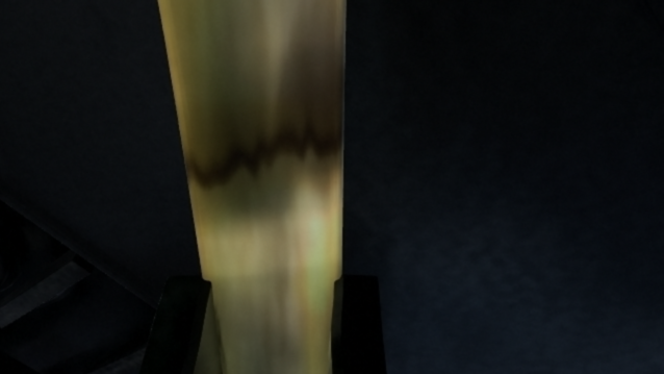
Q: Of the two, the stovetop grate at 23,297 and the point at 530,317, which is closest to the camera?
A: point at 530,317
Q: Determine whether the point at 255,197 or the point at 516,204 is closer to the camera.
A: point at 255,197
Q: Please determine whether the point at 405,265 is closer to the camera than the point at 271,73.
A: no
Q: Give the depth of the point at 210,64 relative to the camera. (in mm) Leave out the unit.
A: 80
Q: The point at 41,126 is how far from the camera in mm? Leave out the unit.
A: 234
